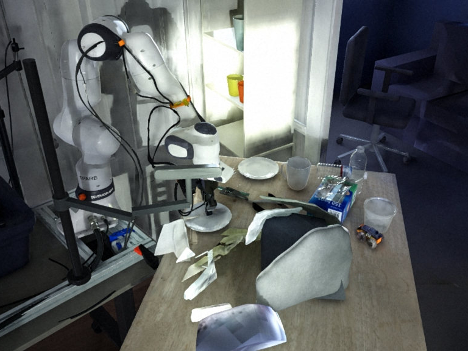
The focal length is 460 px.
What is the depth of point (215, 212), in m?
1.674
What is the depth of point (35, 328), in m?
1.335
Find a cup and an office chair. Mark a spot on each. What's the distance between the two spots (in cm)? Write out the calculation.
Cup: at (240, 45), depth ≈ 190.0 cm
Office chair: at (373, 95), depth ≈ 326.2 cm
Gap in the image plane ≈ 87.1 cm
Depth gap = 326.2 − 190.0 = 136.2 cm
Straight-line distance = √(gap in the image plane² + depth gap²) = √(87.1² + 136.2²) = 161.7 cm
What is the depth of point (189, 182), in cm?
122.9
